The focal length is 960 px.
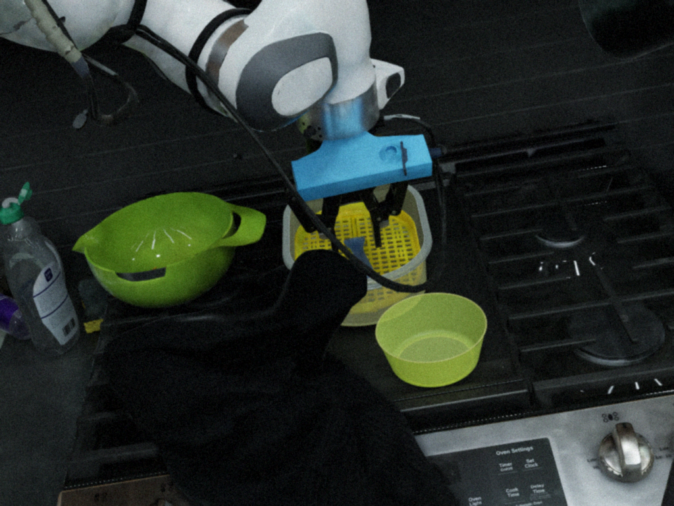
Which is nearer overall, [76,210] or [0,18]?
[0,18]

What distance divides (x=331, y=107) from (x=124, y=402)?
0.378m

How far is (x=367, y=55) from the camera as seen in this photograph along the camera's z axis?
0.937 meters

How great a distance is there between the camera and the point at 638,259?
1251 millimetres

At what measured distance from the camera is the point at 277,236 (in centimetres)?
133.4

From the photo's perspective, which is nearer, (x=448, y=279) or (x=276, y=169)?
(x=276, y=169)

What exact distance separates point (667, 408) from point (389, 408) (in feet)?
0.908

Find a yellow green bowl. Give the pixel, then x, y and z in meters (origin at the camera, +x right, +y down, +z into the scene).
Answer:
[440, 342], at (0.114, 0.100, 1.063)

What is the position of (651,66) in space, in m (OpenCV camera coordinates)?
(0.458, -0.272, 1.398)

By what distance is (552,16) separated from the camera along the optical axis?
1350 millimetres

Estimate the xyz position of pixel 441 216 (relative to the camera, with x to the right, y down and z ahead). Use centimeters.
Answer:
(11.3, -4.0, 104.2)

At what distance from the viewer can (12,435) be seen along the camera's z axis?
120.3 cm

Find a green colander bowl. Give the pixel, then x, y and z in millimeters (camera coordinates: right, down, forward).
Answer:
(158, 232), at (-238, -27, 1280)

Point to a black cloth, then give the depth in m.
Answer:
(267,363), 1.014 m

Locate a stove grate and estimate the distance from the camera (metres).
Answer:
[463, 179], 1.366 metres

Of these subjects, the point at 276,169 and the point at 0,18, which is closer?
the point at 0,18

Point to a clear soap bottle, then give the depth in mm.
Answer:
(37, 262), 1264 mm

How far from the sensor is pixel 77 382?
4.182 feet

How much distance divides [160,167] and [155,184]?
1.20 inches

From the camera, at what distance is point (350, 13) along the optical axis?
0.885 metres

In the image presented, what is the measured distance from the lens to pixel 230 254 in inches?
46.09

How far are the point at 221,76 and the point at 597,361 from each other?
1.717 feet
